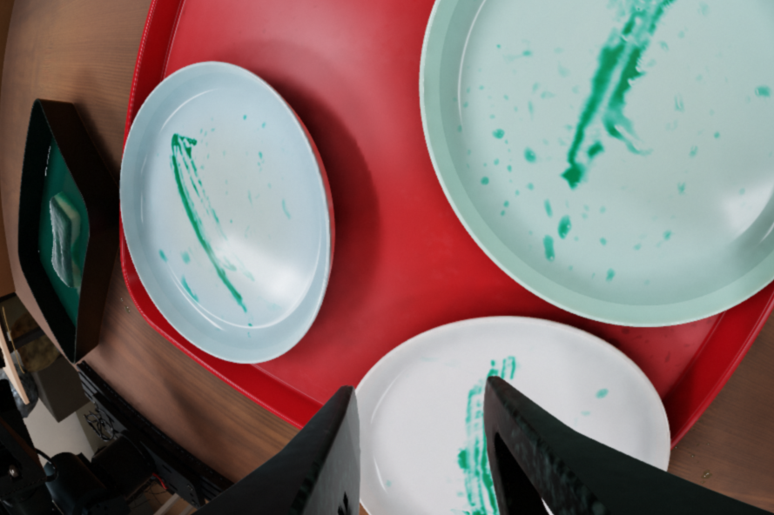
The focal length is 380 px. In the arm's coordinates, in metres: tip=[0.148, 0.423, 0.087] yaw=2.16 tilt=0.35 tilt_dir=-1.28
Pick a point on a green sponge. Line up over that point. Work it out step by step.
Green sponge: at (64, 263)
Going straight down, the gripper lands at: (476, 275)
Error right in the image ≈ -0.411 m
Error up in the image ≈ -0.012 m (measured parallel to the ground, though from here the point appears above the landing spot)
Image right, in the arm's axes = (cos(yaw), sin(yaw)) = (cos(2.16), sin(2.16)) = (-0.556, 0.831)
Image up, in the arm's axes = (-sin(yaw), cos(yaw)) = (-0.831, -0.556)
Move = error right × image right + error up × image up = -0.411 × (-0.556, 0.831) + (-0.012) × (-0.831, -0.556) = (0.238, -0.335) m
Target = tip + move = (0.148, 0.423) + (0.238, -0.335) = (0.386, 0.088) m
Distance to move = √(0.238² + (-0.335)²) = 0.411 m
Lined up already (within 0.02 m)? 0.411 ≥ 0.02, so no
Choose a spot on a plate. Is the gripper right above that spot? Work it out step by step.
Plate: at (672, 137)
Going straight down, the gripper lands at: (476, 275)
Error right in the image ≈ 0.086 m
Error up in the image ≈ 0.070 m
Image right, in the arm's axes = (cos(yaw), sin(yaw)) = (cos(2.16), sin(2.16)) = (-0.556, 0.831)
Image up, in the arm's axes = (-sin(yaw), cos(yaw)) = (-0.831, -0.556)
Move = error right × image right + error up × image up = 0.086 × (-0.556, 0.831) + 0.070 × (-0.831, -0.556) = (-0.106, 0.033) m
Target = tip + move = (0.148, 0.423) + (-0.106, 0.033) = (0.042, 0.456) m
Distance to move = √((-0.106)² + 0.033²) = 0.111 m
Lined up (within 0.02 m)? 0.111 ≥ 0.02, so no
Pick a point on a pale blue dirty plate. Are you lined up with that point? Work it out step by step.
Pale blue dirty plate: at (249, 190)
Going straight down, the gripper lands at: (476, 275)
Error right in the image ≈ -0.128 m
Error up in the image ≈ 0.045 m
Image right, in the arm's axes = (cos(yaw), sin(yaw)) = (cos(2.16), sin(2.16)) = (-0.556, 0.831)
Image up, in the arm's axes = (-sin(yaw), cos(yaw)) = (-0.831, -0.556)
Move = error right × image right + error up × image up = -0.128 × (-0.556, 0.831) + 0.045 × (-0.831, -0.556) = (0.034, -0.131) m
Target = tip + move = (0.148, 0.423) + (0.034, -0.131) = (0.182, 0.292) m
Distance to move = √(0.034² + (-0.131)²) = 0.135 m
Lined up (within 0.02 m)? 0.135 ≥ 0.02, so no
